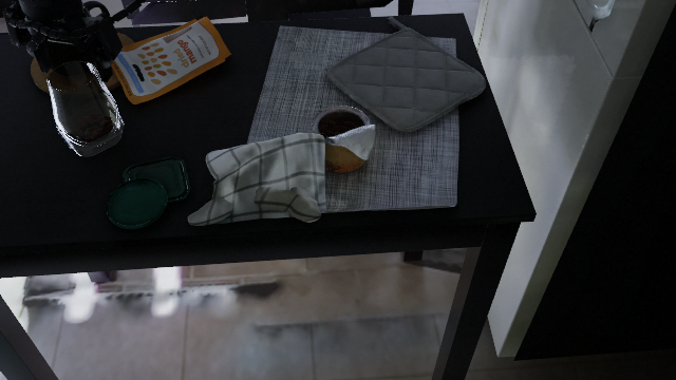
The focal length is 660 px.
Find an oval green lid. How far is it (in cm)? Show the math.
Pixel: (151, 200)
Edges: (107, 213), (166, 193)
Size in pixels = √((166 - 107)² + (213 - 193)²) = 62 px
Physical size ≈ 8.5 cm
Depth = focal length × physical size / size in pixels = 660 × 8.5 / 62 = 90.5 cm
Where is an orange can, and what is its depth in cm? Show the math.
Pixel: (346, 157)
Edges: (337, 105), (357, 169)
Size in pixels = √((357 - 337)² + (169 - 105)²) = 67 px
Physical size ≈ 10.2 cm
Depth = focal length × physical size / size in pixels = 660 × 10.2 / 67 = 100.5 cm
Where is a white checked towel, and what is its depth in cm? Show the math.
Pixel: (280, 189)
Edges: (255, 142), (257, 218)
Size in pixels = √((257 - 255)² + (218 - 142)²) = 76 px
Physical size ≈ 10.7 cm
Depth = focal length × physical size / size in pixels = 660 × 10.7 / 76 = 92.9 cm
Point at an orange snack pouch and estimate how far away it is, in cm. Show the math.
Pixel: (199, 48)
Edges: (119, 82), (218, 32)
Size in pixels = √((218 - 119)² + (82 - 32)²) = 111 px
Physical size ≈ 18.7 cm
Depth = focal length × physical size / size in pixels = 660 × 18.7 / 111 = 111.2 cm
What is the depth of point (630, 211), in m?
1.16
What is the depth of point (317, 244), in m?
0.98
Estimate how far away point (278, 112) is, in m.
1.08
